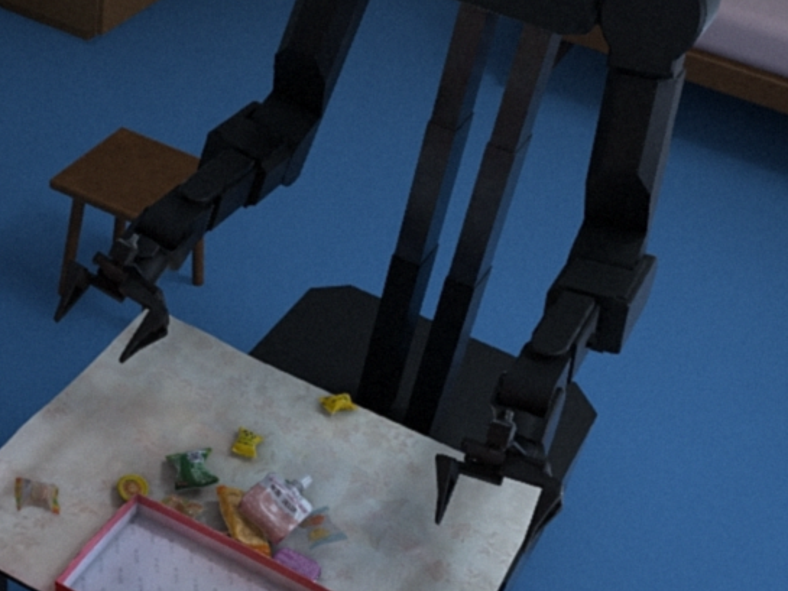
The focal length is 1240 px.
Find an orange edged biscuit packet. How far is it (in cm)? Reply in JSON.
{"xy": [242, 532], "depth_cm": 149.4}
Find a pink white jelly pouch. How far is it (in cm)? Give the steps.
Pixel: (278, 510)
Opposite edges: (258, 482), (299, 523)
Apparent size = √((299 - 258)² + (523 - 482)²) = 58 px
Actual size ≈ 7.1 cm
Depth = focal length × actual size / apparent size = 1240 × 7.1 / 58 = 151.8 cm
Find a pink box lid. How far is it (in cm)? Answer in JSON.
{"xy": [198, 588], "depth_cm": 145.5}
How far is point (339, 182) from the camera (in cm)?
325.0
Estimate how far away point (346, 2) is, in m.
1.663
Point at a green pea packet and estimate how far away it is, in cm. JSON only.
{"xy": [188, 479], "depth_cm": 155.3}
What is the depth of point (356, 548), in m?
1.533
